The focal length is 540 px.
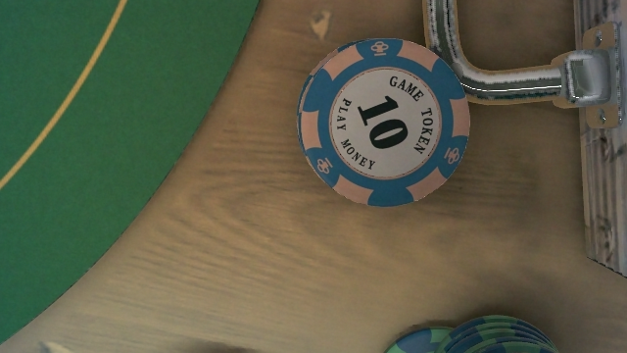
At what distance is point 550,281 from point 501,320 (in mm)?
20

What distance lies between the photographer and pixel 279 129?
0.527ft

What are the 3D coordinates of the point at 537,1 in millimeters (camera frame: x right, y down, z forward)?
(64, -50, 153)

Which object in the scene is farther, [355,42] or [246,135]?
[246,135]

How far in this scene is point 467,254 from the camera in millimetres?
161

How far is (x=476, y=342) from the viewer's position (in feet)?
0.49

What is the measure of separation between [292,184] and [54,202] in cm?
7.3

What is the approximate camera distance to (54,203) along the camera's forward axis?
0.16 metres

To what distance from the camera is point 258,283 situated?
165 millimetres

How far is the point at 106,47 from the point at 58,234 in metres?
0.06

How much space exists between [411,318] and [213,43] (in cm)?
10.1

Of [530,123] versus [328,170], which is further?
[530,123]

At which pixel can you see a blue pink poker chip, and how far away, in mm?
(371, 135), 127 mm

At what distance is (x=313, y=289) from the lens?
6.48 inches

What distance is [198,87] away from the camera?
158mm

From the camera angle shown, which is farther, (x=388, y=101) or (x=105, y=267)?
(x=105, y=267)

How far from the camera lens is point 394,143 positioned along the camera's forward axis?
127 millimetres

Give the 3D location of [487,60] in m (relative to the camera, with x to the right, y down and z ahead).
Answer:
(0.050, -0.034, 0.156)

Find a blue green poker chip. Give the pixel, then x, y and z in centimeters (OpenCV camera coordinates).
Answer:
(480, 322), at (4.8, 4.2, 15.5)
